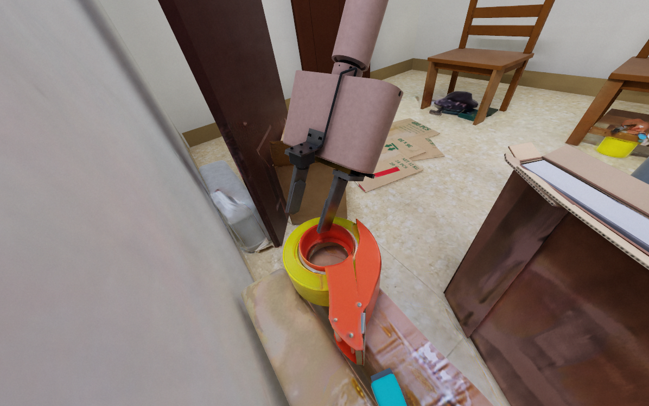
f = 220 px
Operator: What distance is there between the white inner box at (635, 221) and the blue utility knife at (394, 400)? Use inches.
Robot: 18.7 inches
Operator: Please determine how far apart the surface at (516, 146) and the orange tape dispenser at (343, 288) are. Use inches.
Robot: 21.5 inches
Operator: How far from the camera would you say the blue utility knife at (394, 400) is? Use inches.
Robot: 8.4 inches
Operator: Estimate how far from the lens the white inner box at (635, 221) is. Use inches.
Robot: 13.4 inches
